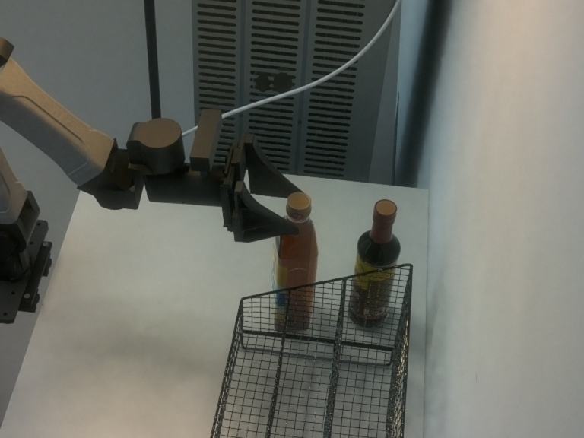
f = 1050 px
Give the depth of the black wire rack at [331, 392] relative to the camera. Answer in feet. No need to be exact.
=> 4 feet.
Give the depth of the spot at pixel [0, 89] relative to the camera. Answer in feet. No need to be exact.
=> 4 feet.
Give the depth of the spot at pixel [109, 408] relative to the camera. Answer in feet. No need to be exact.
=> 5 feet.
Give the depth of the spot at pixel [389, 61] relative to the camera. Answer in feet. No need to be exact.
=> 11 feet.
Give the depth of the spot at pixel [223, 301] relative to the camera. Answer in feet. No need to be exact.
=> 5 feet.
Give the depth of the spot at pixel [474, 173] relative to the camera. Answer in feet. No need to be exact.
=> 4 feet.
